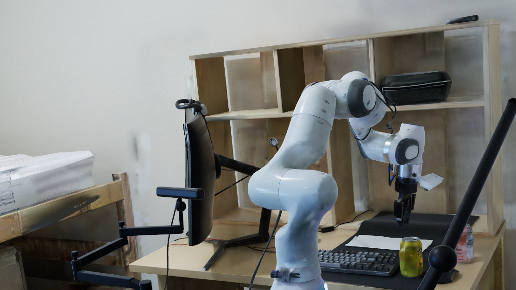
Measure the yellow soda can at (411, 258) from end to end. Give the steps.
True size ≈ 12.9 cm
Endpoints: (411, 236), (411, 278)
Apparent size = 278 - 236 = 42 px
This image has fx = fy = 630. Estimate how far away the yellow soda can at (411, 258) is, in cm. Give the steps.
Depth = focal length * true size / apparent size = 630 * 12.9 / 42 = 193.5 cm
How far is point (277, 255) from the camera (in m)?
1.655
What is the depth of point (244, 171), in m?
2.448
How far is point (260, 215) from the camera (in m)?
2.887
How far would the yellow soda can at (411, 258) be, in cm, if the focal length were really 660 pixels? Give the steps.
Depth = focal length * true size / apparent size = 660 * 12.9 / 42 = 202.7 cm
